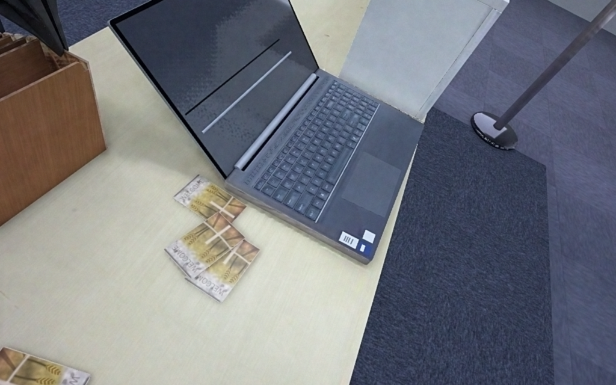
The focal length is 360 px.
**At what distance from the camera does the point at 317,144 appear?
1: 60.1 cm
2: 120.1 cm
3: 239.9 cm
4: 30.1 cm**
1

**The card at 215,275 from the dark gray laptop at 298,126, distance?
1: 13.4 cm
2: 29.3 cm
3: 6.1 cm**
2

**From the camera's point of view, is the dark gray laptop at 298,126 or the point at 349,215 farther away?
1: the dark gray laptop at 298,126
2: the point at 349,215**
1

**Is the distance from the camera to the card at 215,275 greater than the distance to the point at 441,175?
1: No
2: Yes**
1

